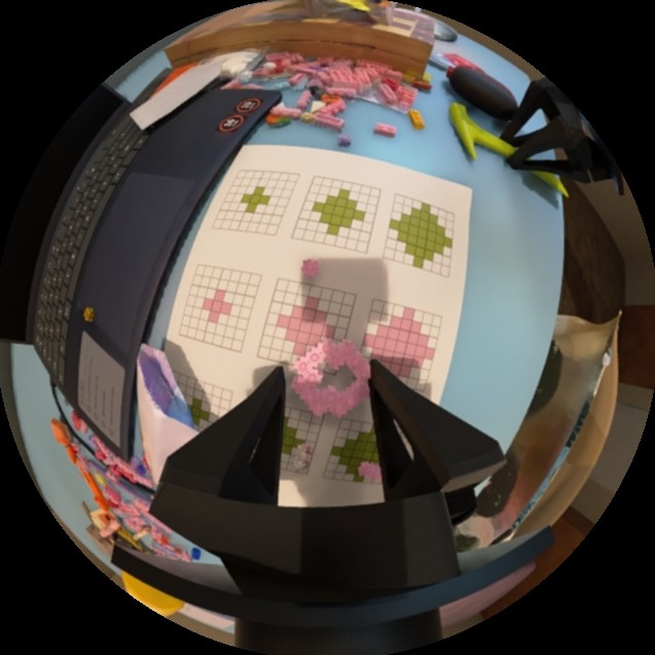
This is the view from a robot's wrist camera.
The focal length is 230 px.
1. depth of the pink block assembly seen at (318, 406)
0.112 m
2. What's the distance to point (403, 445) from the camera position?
0.089 m
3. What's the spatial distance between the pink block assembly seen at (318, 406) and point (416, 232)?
0.113 m
